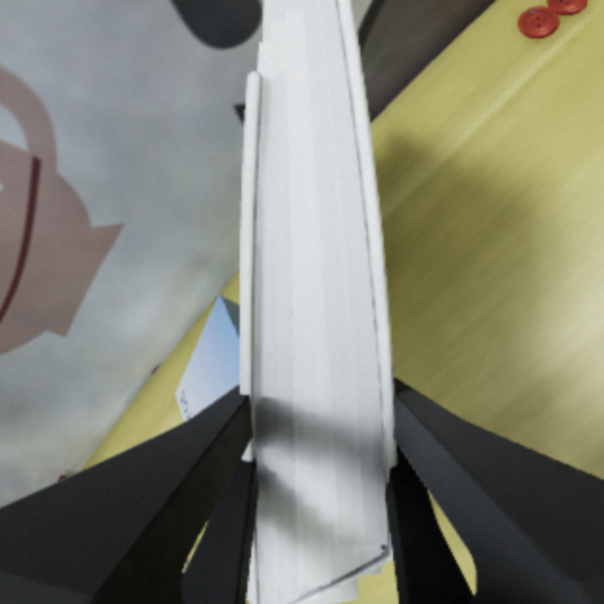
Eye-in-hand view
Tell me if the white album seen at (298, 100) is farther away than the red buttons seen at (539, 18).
No.

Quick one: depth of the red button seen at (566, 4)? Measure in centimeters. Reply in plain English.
The red button seen at (566, 4) lies at roughly 19.7 centimetres from the camera.

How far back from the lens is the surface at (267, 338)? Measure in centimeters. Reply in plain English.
The range from the camera to the surface at (267, 338) is 8.0 centimetres.

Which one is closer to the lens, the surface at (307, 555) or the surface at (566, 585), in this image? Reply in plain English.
In the depth comparison of the surface at (307, 555) and the surface at (566, 585), the closer one is the surface at (566, 585).

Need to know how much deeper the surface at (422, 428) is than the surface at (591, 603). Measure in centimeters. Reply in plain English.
Along the optical axis, the surface at (422, 428) lies beyond the surface at (591, 603) by 4.2 centimetres.

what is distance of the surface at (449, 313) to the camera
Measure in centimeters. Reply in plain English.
The depth of the surface at (449, 313) is 23.0 centimetres.

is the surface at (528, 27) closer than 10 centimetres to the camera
No.

